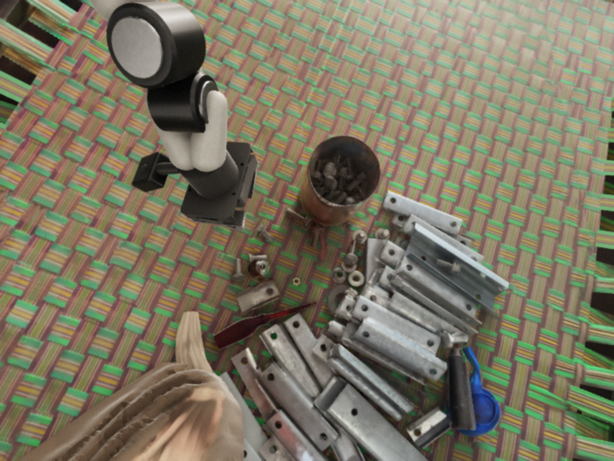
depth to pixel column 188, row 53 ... 0.329m
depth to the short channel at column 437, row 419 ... 0.605m
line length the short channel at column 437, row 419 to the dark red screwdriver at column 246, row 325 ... 0.332m
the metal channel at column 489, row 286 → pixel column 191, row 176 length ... 0.516m
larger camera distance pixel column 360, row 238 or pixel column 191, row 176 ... Pixel column 360, row 238
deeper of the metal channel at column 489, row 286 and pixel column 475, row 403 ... The metal channel at column 489, row 286
